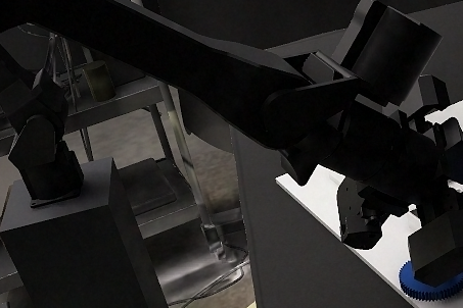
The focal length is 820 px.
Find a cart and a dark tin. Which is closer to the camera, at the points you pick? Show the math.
Cart: pixel (181, 209), depth ≈ 234.5 cm
Dark tin: pixel (102, 82), depth ≈ 213.1 cm
Comparison: 213.1 < 234.5
Answer: dark tin
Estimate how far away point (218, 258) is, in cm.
245.6
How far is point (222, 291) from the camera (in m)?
2.346
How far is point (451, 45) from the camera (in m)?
1.248
